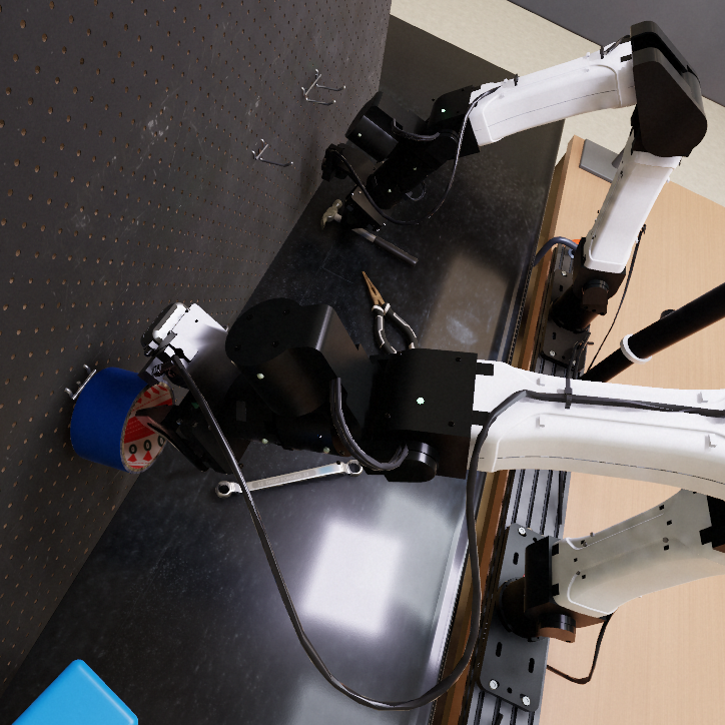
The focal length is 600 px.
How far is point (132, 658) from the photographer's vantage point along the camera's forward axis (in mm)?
581

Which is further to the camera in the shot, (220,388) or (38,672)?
(38,672)

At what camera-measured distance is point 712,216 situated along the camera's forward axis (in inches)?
54.51

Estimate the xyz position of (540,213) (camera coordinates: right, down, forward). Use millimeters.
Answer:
(336, -284, 1163)

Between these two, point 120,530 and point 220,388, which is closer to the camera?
point 220,388

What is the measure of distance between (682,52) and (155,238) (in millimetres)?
1068

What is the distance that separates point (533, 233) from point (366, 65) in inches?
16.80

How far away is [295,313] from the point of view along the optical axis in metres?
0.377

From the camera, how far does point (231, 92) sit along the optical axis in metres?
0.576

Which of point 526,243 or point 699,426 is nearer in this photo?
point 699,426

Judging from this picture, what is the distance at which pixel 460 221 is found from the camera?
1.079 metres

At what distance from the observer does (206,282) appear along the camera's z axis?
0.675 metres

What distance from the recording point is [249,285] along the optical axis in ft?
2.722

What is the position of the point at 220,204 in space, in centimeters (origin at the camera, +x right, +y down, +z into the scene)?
(-15.6, -17.3, 64.0)

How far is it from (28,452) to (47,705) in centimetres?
17.5

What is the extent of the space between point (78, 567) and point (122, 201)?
379 mm

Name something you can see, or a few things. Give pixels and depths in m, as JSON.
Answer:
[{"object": "silver wrench", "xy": [281, 481], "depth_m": 0.712}]

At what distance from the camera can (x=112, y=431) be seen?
1.526 feet
